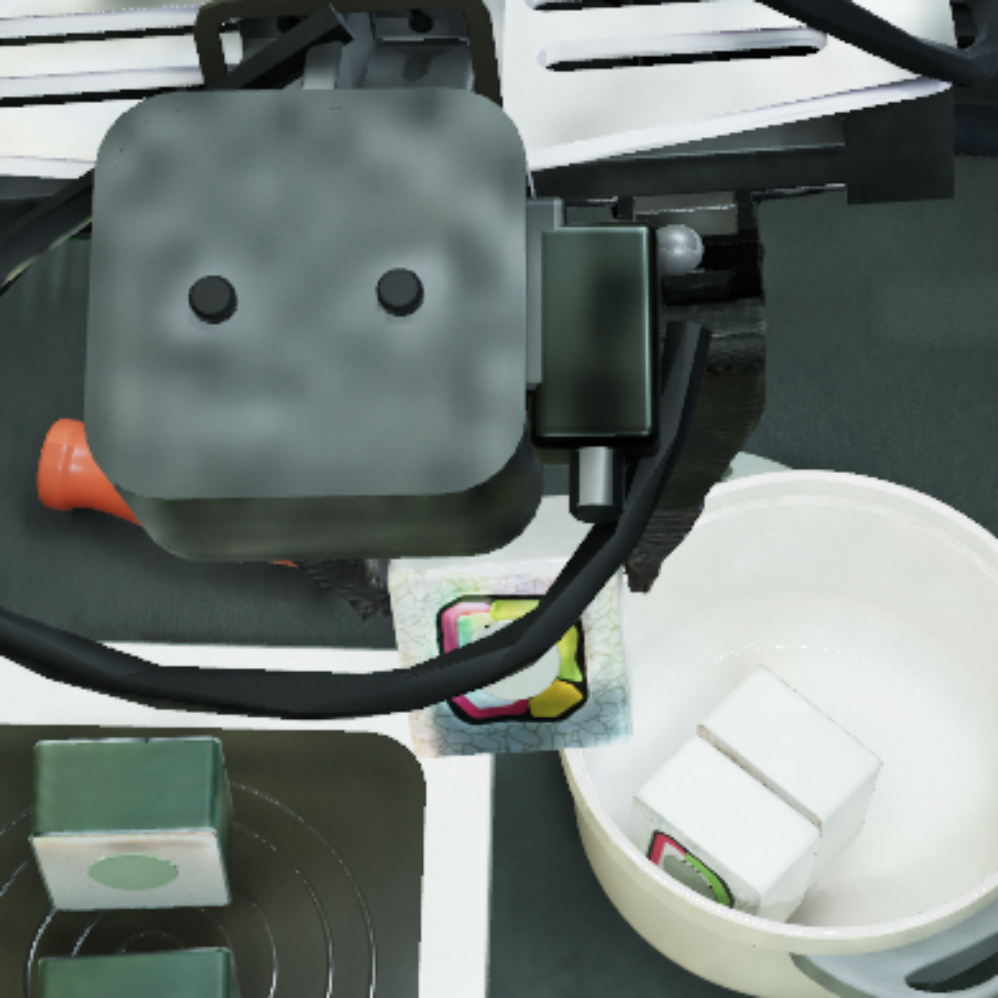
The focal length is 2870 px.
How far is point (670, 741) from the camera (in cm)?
68.3
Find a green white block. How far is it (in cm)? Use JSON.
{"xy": [113, 792], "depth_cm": 58.6}
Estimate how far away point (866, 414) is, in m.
0.738
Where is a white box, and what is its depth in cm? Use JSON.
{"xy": [828, 774], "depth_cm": 64.1}
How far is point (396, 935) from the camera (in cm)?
61.9
